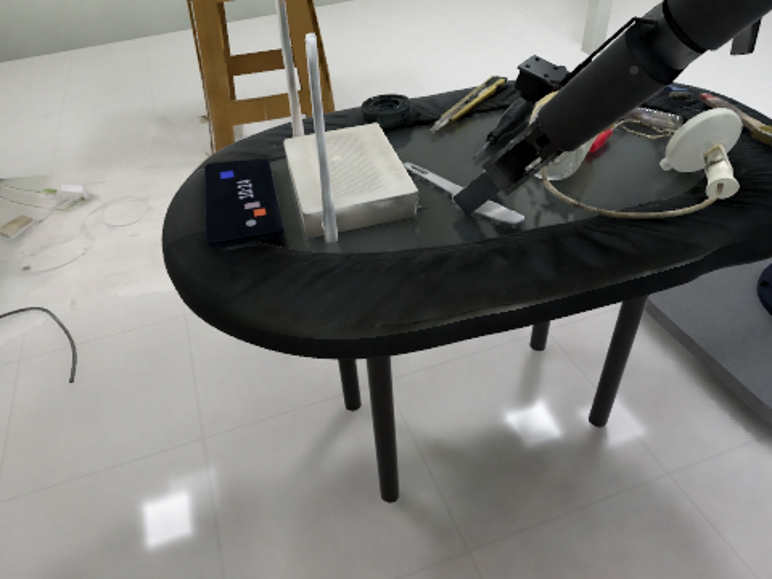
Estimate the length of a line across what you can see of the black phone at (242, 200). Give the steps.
Real size: about 6.7 cm
Edges: (206, 207), (276, 195)
Apparent size = sqrt((276 - 206)^2 + (207 - 195)^2) = 71 px
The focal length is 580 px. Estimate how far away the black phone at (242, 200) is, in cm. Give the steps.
Depth = focal length * real size / apparent size = 580 * 6.7 / 71 = 54.7 cm
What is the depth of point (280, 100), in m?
1.479
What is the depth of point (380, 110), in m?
0.668
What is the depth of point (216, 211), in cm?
54.0
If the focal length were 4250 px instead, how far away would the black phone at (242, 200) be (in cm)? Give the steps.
Depth = focal length * real size / apparent size = 4250 * 6.7 / 71 = 401.1 cm
